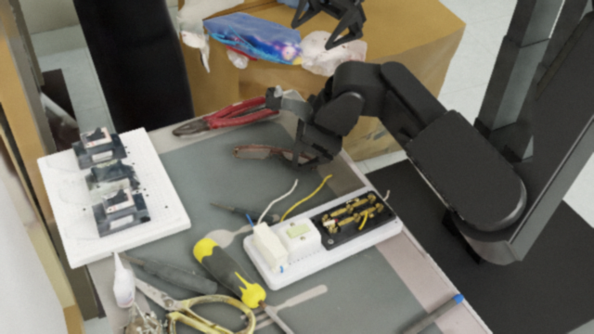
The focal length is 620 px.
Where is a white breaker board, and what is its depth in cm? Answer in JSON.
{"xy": [120, 182], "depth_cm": 95.7}
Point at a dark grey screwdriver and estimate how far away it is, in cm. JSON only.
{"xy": [256, 215], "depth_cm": 96.4}
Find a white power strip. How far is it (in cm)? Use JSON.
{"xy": [307, 233], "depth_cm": 89.9}
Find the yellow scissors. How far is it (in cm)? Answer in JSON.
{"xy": [158, 295], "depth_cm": 86.1}
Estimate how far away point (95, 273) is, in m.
0.891
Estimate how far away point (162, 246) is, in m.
0.930
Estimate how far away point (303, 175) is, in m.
1.044
